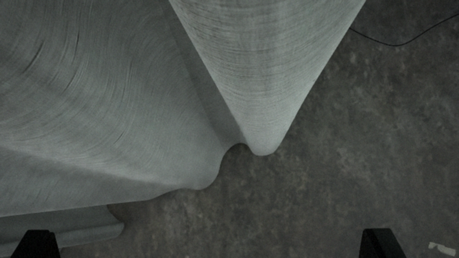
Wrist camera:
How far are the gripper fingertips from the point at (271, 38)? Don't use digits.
sixty-one millimetres
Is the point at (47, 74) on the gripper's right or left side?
left
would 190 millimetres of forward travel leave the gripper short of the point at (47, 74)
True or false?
false
